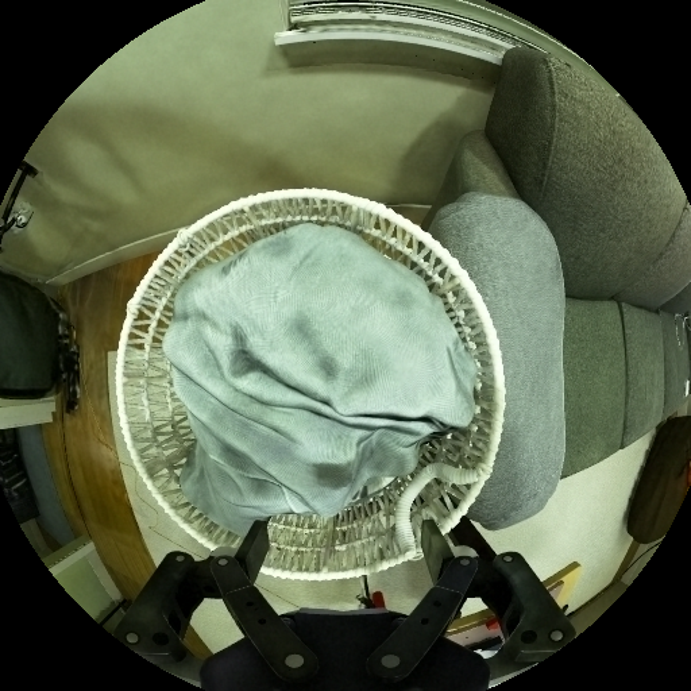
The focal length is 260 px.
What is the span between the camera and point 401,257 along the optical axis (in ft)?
1.160

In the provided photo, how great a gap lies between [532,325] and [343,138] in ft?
2.190

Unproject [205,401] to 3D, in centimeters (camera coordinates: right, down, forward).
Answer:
(-15.0, 6.0, 24.3)

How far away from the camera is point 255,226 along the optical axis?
33.2cm

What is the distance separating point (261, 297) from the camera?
25.4 centimetres

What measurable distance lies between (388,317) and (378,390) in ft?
0.253

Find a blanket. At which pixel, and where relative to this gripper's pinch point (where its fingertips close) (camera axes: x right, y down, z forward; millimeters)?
[293,362], offset (-48, -92, 106)

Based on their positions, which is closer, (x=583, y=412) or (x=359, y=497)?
(x=359, y=497)

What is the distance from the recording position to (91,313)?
1.031 metres

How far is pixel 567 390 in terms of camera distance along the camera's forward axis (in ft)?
1.775

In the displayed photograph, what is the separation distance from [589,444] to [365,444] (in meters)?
0.838

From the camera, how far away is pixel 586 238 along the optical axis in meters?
0.345

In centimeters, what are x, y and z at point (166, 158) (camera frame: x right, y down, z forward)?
(-54.1, -56.6, 49.4)

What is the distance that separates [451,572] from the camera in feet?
0.219

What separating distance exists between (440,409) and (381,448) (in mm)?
87

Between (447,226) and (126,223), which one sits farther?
(126,223)

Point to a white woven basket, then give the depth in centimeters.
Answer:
(355, 205), 28.1 centimeters

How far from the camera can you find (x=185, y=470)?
310mm

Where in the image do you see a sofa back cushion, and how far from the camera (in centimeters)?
(559, 174), 26.4 centimeters

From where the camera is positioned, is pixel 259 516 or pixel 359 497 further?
pixel 359 497
